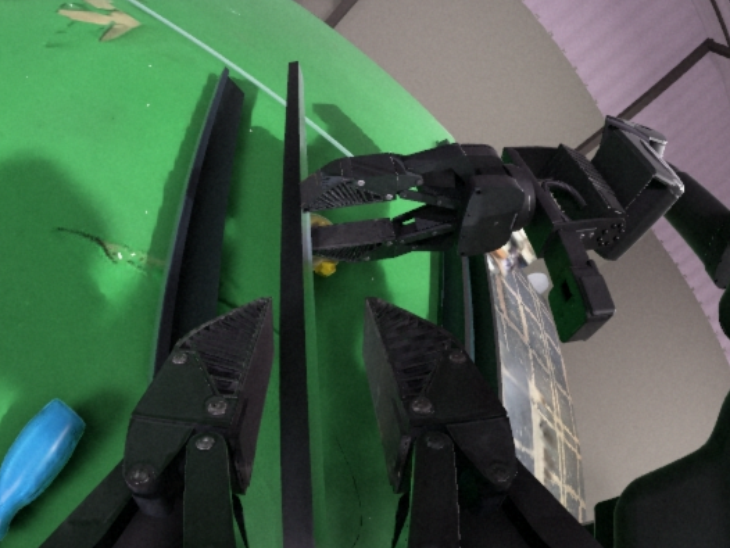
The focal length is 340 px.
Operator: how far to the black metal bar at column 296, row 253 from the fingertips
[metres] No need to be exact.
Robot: Around 0.08 m
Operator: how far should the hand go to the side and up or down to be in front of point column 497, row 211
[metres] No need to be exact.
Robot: 0.13 m right, 0.03 m up
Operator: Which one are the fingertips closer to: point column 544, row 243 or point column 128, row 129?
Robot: Point column 544, row 243
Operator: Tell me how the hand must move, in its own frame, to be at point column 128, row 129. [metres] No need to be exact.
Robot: 0.19 m left, 0.11 m up, 0.20 m forward
